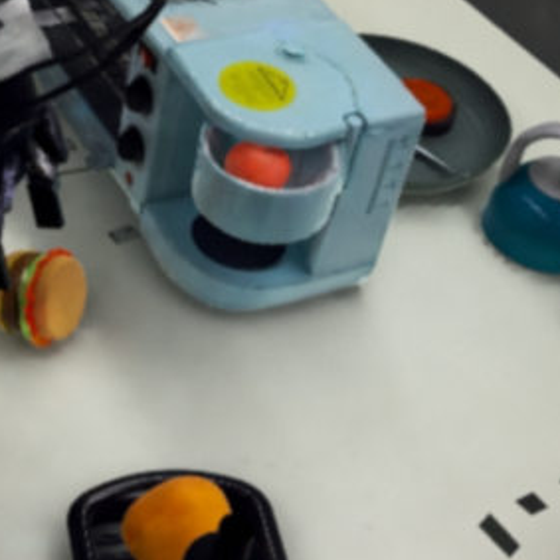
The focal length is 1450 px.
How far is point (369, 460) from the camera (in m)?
1.19
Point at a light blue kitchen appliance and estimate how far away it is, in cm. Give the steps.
Position in the image: (258, 248)
Endpoints: (142, 236), (344, 21)
Size in the image = sqrt((344 - 142)^2 + (236 - 21)^2) = 295 px
Real size ≈ 26.1 cm
Distance = focal length * real size / size in the image = 1450 * 26.1 / 295 = 128.3 cm
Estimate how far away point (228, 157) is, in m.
1.15
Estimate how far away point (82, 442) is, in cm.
113.6
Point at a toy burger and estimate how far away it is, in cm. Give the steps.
Position in the image: (62, 291)
Endpoints: (19, 334), (61, 249)
Size in the image = sqrt((61 - 19)^2 + (334 - 249)^2) = 95 px
Real size ≈ 7.7 cm
Distance = focal length * real size / size in the image = 1450 * 7.7 / 95 = 117.5 cm
